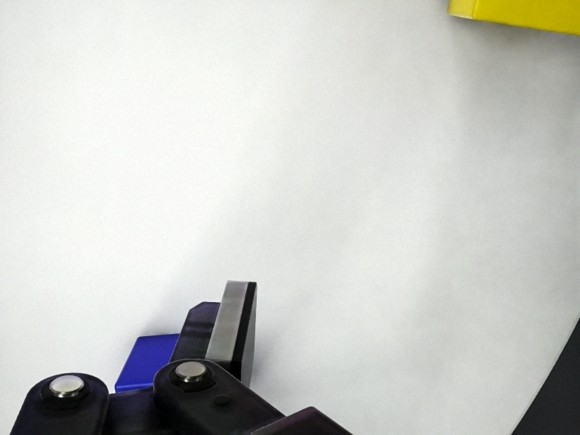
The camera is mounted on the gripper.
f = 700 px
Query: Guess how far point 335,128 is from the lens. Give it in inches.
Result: 13.6 inches
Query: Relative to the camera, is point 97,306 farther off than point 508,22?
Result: yes
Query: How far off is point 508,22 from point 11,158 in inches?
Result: 9.7 inches
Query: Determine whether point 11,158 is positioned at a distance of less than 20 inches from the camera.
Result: yes
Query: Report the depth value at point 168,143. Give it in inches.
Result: 13.7 inches
